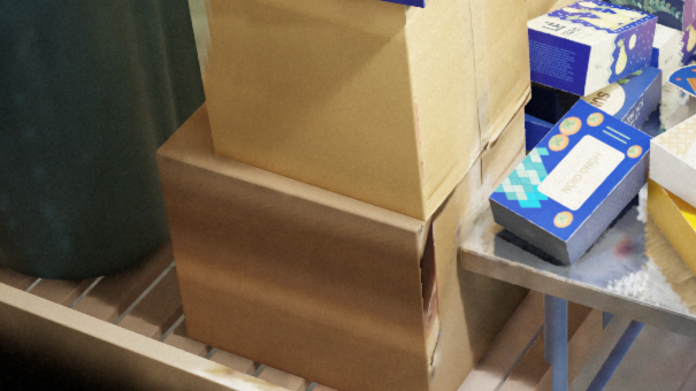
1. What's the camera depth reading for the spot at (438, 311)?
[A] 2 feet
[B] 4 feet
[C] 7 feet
[C]
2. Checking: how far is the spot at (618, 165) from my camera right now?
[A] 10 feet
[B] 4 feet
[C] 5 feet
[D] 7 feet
[D]
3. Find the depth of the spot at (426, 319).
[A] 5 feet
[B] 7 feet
[B]
